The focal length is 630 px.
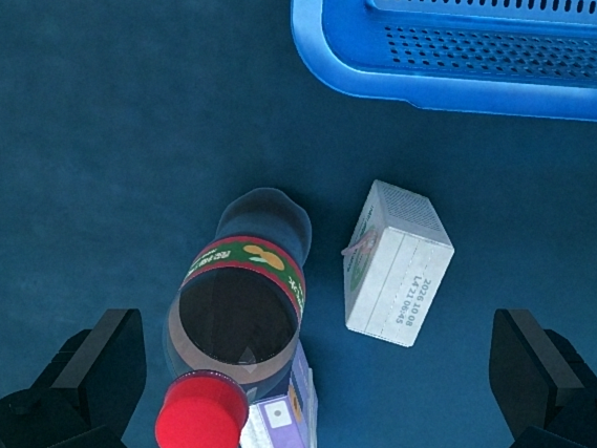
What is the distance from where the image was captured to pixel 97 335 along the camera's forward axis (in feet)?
0.447

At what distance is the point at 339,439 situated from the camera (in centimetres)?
50.2

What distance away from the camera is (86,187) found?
1.474 feet

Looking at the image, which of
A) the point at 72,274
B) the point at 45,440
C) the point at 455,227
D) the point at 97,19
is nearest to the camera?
the point at 45,440

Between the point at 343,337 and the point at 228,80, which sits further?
the point at 343,337

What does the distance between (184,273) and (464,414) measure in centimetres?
24.4

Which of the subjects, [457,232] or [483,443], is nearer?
[457,232]

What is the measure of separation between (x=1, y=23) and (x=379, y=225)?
278 mm

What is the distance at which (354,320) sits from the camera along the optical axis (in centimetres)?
35.1

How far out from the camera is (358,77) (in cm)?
31.1

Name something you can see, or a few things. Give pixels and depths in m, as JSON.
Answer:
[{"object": "white milk carton", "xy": [392, 271], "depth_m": 0.342}, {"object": "blue basket", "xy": [340, 49], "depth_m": 0.315}, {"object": "cola bottle", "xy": [257, 329], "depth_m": 0.263}]

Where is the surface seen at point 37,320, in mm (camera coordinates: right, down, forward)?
(-198, 74, 485)

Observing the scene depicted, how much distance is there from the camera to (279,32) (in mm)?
409

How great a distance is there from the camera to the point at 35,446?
9.9 cm

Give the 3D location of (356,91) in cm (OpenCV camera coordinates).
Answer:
(2.9, -6.5, 31.3)

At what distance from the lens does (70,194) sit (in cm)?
45.2

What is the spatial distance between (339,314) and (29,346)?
0.241m

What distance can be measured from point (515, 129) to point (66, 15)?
0.992 ft
